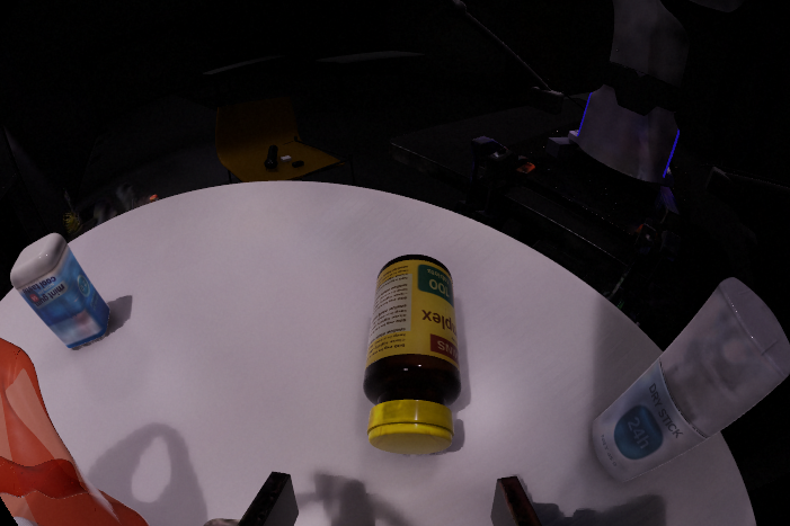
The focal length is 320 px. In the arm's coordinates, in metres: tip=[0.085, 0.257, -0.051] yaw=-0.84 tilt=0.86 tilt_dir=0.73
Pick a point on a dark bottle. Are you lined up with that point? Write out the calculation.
Dark bottle: at (422, 328)
Spot straight below the gripper: (396, 500)
Error right in the picture ≈ 0.013 m
Error up in the picture ≈ 0.074 m
Picture right, in the arm's axes = (cos(yaw), sin(yaw)) = (cos(-0.84), sin(-0.84)) = (0.667, -0.745)
Picture up, in the arm's axes = (-sin(yaw), cos(yaw)) = (0.745, 0.667)
Move = error right × picture right + error up × picture up = 0.013 × (0.667, -0.745) + 0.074 × (0.745, 0.667) = (0.064, 0.040) m
Goal = tip + move = (0.085, 0.257) + (0.064, 0.040) = (0.149, 0.297) m
Distance to move = √(0.064² + 0.040²) = 0.075 m
Lined up (within 0.02 m)? 0.075 ≥ 0.02, so no
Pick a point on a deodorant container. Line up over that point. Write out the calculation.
Deodorant container: at (631, 440)
Spot straight below the gripper: (396, 500)
Error right in the picture ≈ 0.114 m
Error up in the picture ≈ 0.008 m
Picture right, in the arm's axes = (cos(yaw), sin(yaw)) = (cos(-0.84), sin(-0.84)) = (0.667, -0.745)
Picture up, in the arm's axes = (-sin(yaw), cos(yaw)) = (0.745, 0.667)
Move = error right × picture right + error up × picture up = 0.114 × (0.667, -0.745) + 0.008 × (0.745, 0.667) = (0.082, -0.080) m
Goal = tip + move = (0.085, 0.257) + (0.082, -0.080) = (0.167, 0.177) m
Distance to move = √(0.082² + (-0.080)²) = 0.115 m
Lined up already (within 0.02 m)? 0.115 ≥ 0.02, so no
